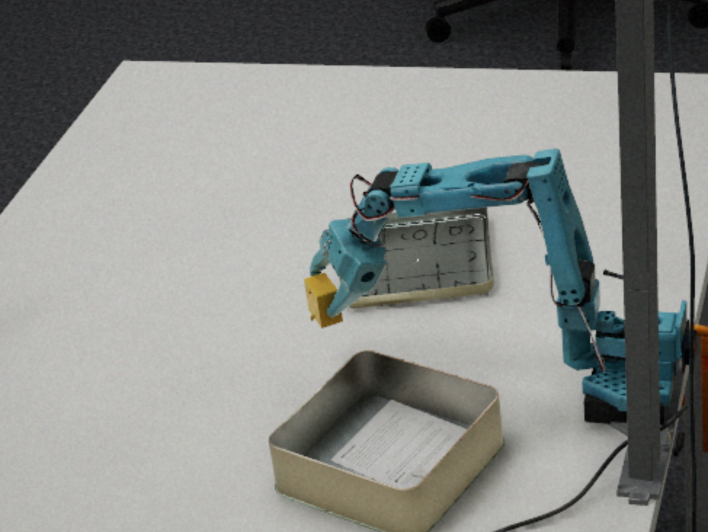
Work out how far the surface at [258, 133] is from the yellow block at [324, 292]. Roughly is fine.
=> 0.6 m.
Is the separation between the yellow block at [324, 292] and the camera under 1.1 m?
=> No.
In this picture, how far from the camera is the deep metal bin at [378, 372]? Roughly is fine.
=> 1.9 m.
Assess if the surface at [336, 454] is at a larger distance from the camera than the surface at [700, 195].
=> No.
